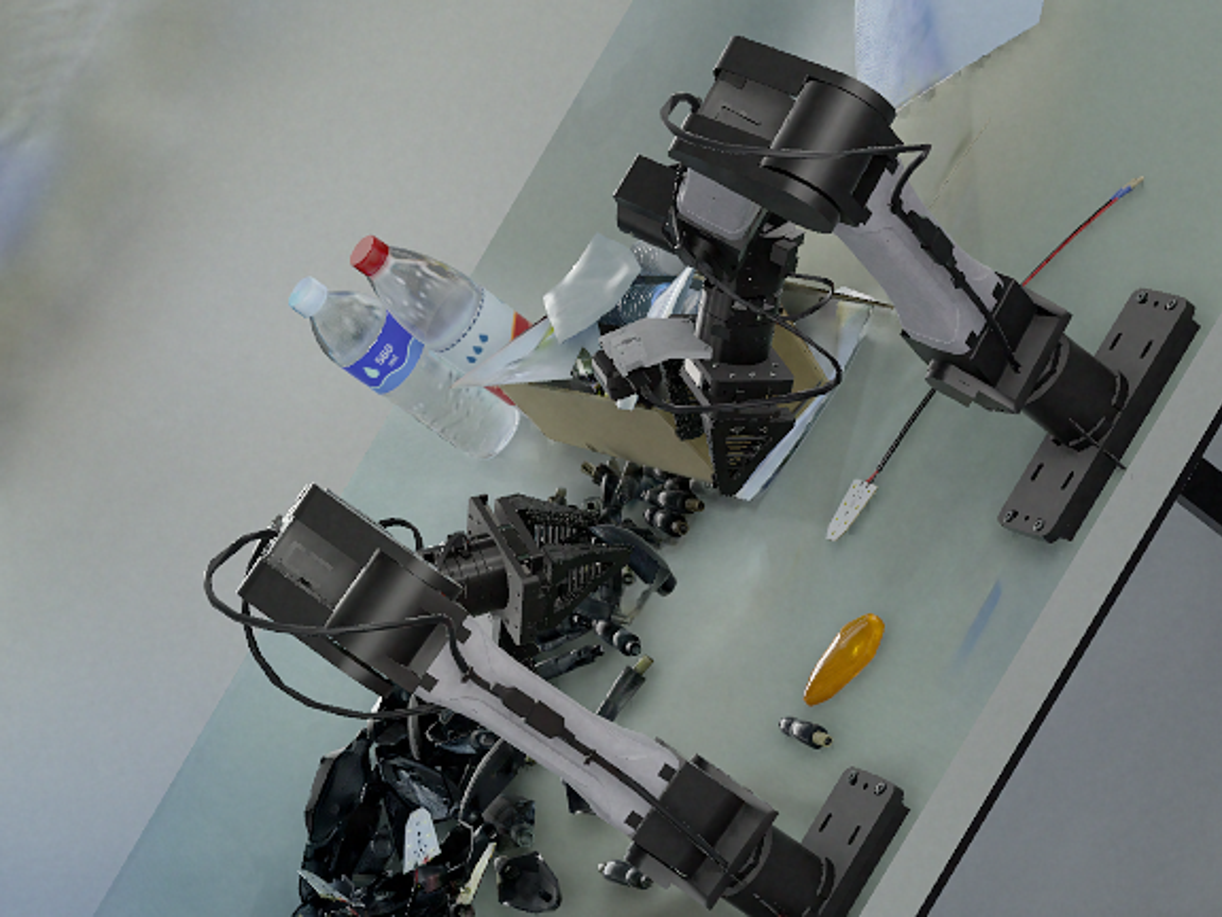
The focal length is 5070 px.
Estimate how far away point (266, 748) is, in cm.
426.4
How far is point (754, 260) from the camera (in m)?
3.621
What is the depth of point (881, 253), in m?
3.403
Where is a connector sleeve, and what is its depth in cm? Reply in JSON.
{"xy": [620, 686], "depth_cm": 386.5}
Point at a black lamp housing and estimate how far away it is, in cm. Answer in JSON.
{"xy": [510, 828], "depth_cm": 386.7}
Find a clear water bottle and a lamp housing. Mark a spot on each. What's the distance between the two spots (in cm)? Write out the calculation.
Clear water bottle: at (431, 298), depth ≈ 411.6 cm
Lamp housing: at (646, 557), depth ≈ 373.4 cm
Offset in the image plane ≈ 27.6 cm
Depth offset = 411.6 − 373.4 = 38.2 cm
Distance = √(offset in the image plane² + depth offset²) = √(27.6² + 38.2²) = 47.1 cm
